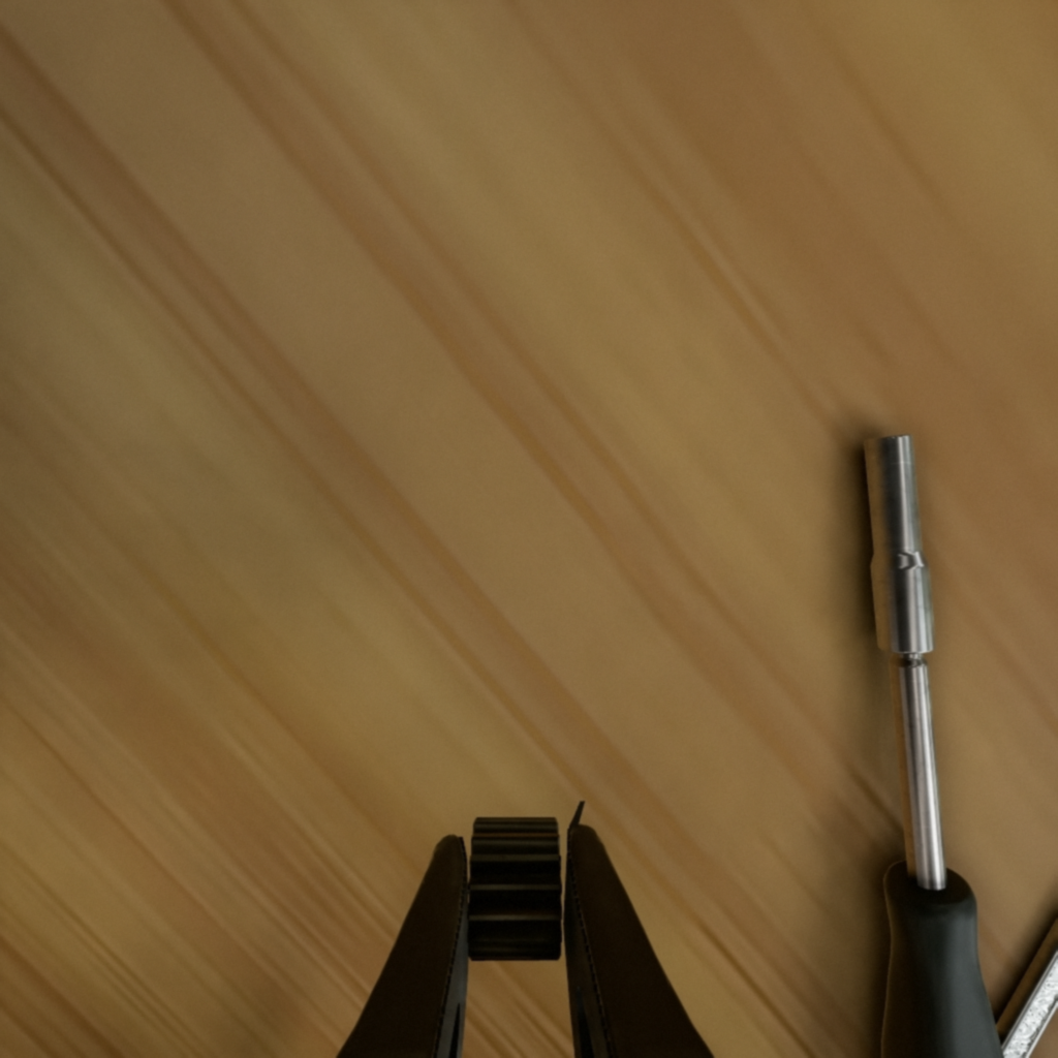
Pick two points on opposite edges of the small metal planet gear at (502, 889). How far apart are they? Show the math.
Physical size ≈ 1.3 cm
Edge pixels: (468, 889), (561, 889)
Size in the image = 561 − 468 = 93 px
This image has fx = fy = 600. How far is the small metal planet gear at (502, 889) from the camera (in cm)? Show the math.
Distance from the camera = focal length × physical size / size in the image = 600 × 1.3 / 93 = 8.4 cm
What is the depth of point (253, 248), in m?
0.140
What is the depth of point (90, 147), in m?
0.138
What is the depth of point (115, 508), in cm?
14.7
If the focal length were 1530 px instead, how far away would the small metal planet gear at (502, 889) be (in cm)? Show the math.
Distance from the camera = focal length × physical size / size in the image = 1530 × 1.3 / 93 = 21.4 cm
